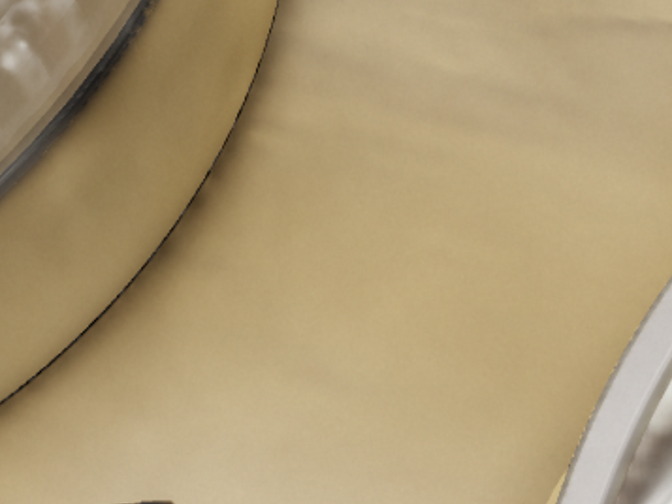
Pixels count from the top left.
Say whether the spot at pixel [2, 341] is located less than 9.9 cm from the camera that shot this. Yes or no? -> No.
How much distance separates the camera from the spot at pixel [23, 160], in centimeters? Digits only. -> 11.4
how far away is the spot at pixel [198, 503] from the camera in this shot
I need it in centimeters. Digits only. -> 14.4
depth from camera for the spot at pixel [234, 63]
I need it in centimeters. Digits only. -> 14.7
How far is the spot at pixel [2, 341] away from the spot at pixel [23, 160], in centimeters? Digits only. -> 2.7
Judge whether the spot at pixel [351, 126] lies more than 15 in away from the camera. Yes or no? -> No.
